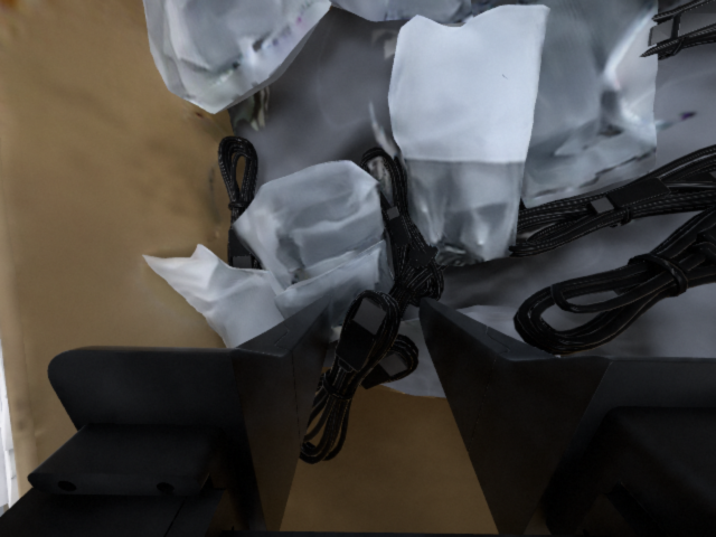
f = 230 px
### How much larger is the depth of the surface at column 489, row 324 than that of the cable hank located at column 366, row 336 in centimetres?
2 cm

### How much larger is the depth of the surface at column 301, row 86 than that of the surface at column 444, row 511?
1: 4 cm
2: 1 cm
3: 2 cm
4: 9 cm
1

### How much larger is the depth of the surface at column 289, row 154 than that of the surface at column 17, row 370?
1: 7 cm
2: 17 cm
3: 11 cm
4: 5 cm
1

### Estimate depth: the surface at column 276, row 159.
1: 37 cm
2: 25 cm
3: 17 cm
3

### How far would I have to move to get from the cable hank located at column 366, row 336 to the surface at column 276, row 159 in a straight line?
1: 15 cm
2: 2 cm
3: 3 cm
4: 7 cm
1

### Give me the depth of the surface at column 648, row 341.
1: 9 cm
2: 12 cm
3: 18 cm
2

